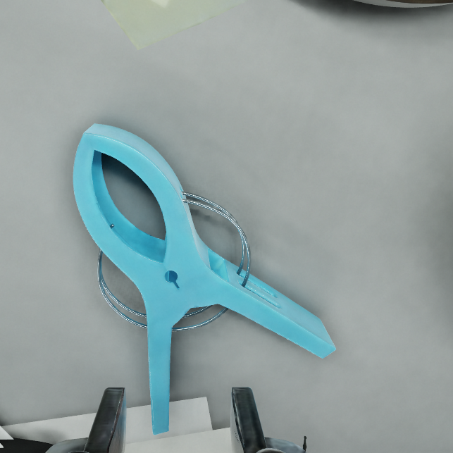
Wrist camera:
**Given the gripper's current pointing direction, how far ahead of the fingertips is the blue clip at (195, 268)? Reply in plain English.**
Projected onto the approach axis, the distance from the fingertips to the blue clip at (195, 268) comes to 0.6 cm.

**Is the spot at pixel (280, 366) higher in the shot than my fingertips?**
Yes.

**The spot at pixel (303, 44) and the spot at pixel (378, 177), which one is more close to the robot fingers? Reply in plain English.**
Between the spot at pixel (303, 44) and the spot at pixel (378, 177), the closer to the fingers is the spot at pixel (378, 177).

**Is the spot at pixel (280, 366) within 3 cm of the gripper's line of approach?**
no

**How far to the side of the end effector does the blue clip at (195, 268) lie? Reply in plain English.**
To line the gripper up with the blue clip at (195, 268), it needs to move 0.7 cm right.

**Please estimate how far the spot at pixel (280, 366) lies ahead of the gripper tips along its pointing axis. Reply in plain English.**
The along-axis distance from the fingertips to the spot at pixel (280, 366) works out to 3.9 cm.

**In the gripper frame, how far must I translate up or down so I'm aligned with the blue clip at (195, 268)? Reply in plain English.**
For the arm to point straight at the blue clip at (195, 268), its up/down shift in the gripper's own frame is 5.0 cm up.

